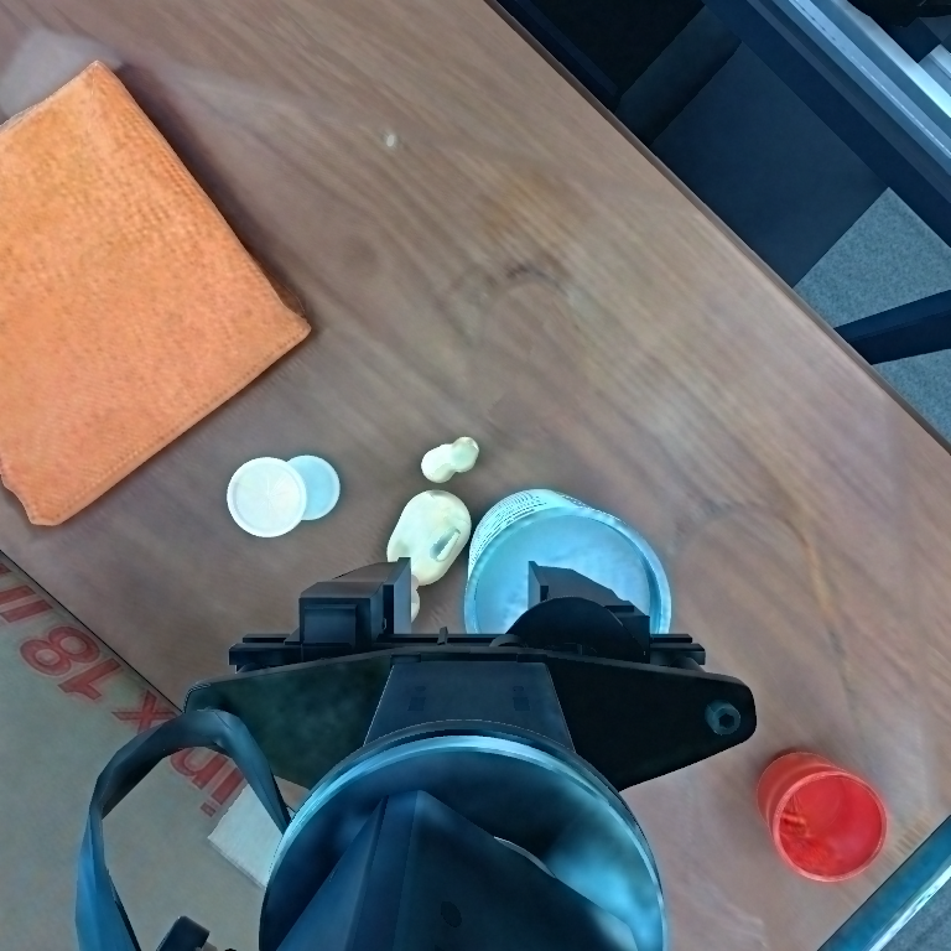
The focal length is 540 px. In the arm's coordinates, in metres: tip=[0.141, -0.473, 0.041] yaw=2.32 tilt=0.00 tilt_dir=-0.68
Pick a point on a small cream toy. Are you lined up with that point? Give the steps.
Small cream toy: at (448, 521)
Spot straight below the gripper: (469, 593)
Offset right in the image ~ -0.010 m
Offset up in the image ~ 0.016 m
Image right, in the arm's axes = (cos(yaw), sin(yaw)) = (cos(2.32), sin(2.32)) = (-0.681, 0.732)
Image up, in the arm's axes = (-sin(yaw), cos(yaw)) = (-0.732, -0.681)
Move = offset right * image right + offset up * image up = -0.010 * (-0.681, 0.732) + 0.016 * (-0.732, -0.681) = (-0.005, -0.018) m
Target = tip + move = (0.141, -0.473) + (-0.005, -0.018) = (0.136, -0.491) m
Distance to move = sqrt((-0.005)**2 + (-0.018)**2) = 0.019 m
Lined up (within 0.02 m)? 0.019 < 0.02, so yes
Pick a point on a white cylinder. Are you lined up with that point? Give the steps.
White cylinder: at (261, 510)
Spot straight below the gripper: (469, 593)
Offset right in the image ~ -0.077 m
Offset up in the image ~ 0.023 m
Image right, in the arm's axes = (cos(yaw), sin(yaw)) = (cos(2.32), sin(2.32)) = (-0.681, 0.732)
Image up, in the arm's axes = (-sin(yaw), cos(yaw)) = (-0.732, -0.681)
Move = offset right * image right + offset up * image up = -0.077 * (-0.681, 0.732) + 0.023 * (-0.732, -0.681) = (0.036, -0.072) m
Target = tip + move = (0.141, -0.473) + (0.036, -0.072) = (0.177, -0.545) m
Distance to move = sqrt(0.036**2 + (-0.072)**2) = 0.080 m
Lined up (within 0.02 m)? 0.080 >= 0.02, so no
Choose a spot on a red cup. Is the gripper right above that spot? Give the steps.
Red cup: at (829, 843)
Spot straight below the gripper: (469, 593)
Offset right in the image ~ 0.159 m
Offset up in the image ~ -0.129 m
Image right, in the arm's axes = (cos(yaw), sin(yaw)) = (cos(2.32), sin(2.32)) = (-0.681, 0.732)
Image up, in the arm's axes = (-sin(yaw), cos(yaw)) = (-0.732, -0.681)
Move = offset right * image right + offset up * image up = 0.159 * (-0.681, 0.732) + (-0.129) * (-0.732, -0.681) = (-0.014, 0.204) m
Target = tip + move = (0.141, -0.473) + (-0.014, 0.204) = (0.127, -0.269) m
Distance to move = sqrt((-0.014)**2 + 0.204**2) = 0.204 m
Lined up (within 0.02 m)? 0.204 >= 0.02, so no
